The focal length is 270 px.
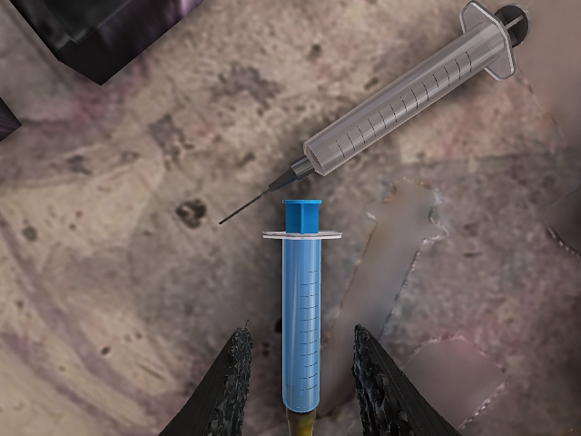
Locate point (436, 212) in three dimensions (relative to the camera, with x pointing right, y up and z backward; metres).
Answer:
(0.061, 0.002, -0.112)

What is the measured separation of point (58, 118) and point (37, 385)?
0.11 m

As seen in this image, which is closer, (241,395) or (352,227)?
(241,395)

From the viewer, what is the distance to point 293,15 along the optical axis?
0.11 metres

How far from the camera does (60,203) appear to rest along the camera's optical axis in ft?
0.36

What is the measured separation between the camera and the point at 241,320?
11.5 centimetres

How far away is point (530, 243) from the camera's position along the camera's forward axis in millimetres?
113

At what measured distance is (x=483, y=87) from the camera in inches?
4.26

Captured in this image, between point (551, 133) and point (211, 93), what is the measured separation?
0.14m

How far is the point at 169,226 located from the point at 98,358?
0.07m

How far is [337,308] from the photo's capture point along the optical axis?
0.375 feet

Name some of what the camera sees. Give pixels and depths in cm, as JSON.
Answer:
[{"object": "blue syringe", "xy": [304, 262], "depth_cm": 9.8}, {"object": "clear syringe", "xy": [474, 47], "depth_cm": 9.3}]

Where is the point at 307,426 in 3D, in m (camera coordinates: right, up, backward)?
(0.007, -0.081, -0.105)

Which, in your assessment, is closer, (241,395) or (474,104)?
(241,395)

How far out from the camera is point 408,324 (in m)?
0.12

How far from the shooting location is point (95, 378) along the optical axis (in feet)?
0.38
